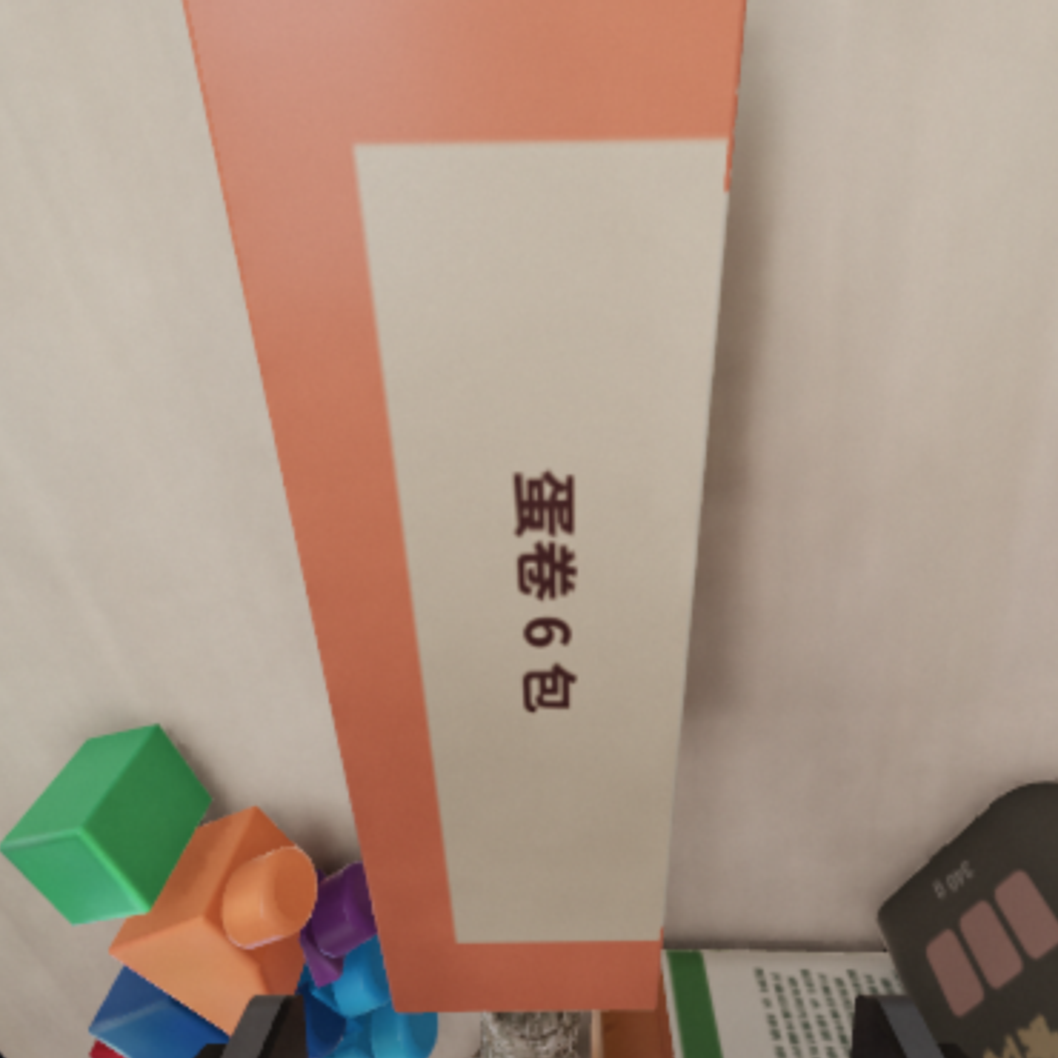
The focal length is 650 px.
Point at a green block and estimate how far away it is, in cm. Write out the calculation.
Location: (130, 824)
Opposite edges: (57, 775), (171, 872)
Apparent span = √((171 - 57)² + (872 - 775)²) = 150 px
Physical span ≈ 4.7 cm
Distance from the camera = focal length × physical span / apparent span = 650 × 4.7 / 150 = 20.4 cm
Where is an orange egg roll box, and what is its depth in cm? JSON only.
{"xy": [481, 181], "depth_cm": 7.3}
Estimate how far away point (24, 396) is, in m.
0.173
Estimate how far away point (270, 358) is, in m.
0.081
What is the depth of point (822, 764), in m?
0.225
